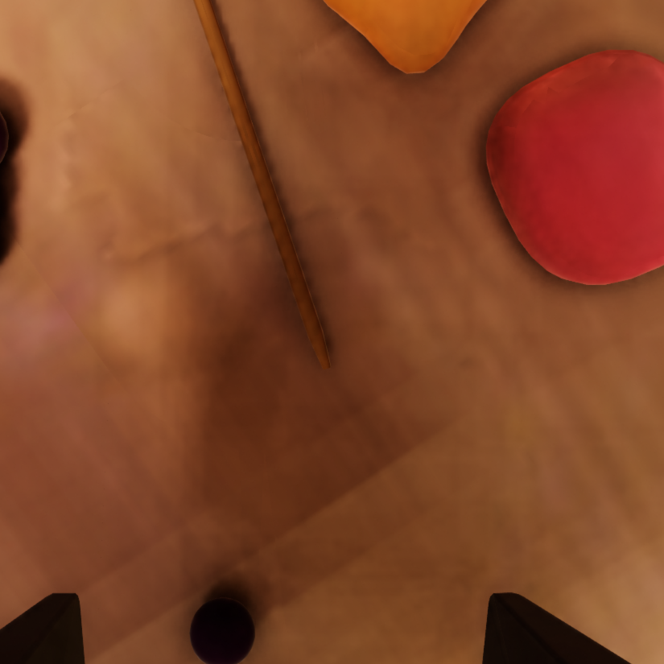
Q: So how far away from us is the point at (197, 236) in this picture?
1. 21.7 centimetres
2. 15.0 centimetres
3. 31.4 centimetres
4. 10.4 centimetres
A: 4. 10.4 centimetres
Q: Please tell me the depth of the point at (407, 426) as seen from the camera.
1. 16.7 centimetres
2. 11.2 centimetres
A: 2. 11.2 centimetres
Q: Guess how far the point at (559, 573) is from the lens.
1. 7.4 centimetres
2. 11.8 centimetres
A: 2. 11.8 centimetres
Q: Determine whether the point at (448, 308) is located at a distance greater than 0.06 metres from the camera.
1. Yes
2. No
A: 1. Yes
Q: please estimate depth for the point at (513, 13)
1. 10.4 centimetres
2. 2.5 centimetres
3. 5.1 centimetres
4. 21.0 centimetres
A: 1. 10.4 centimetres
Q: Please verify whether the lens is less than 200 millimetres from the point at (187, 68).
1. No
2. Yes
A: 2. Yes
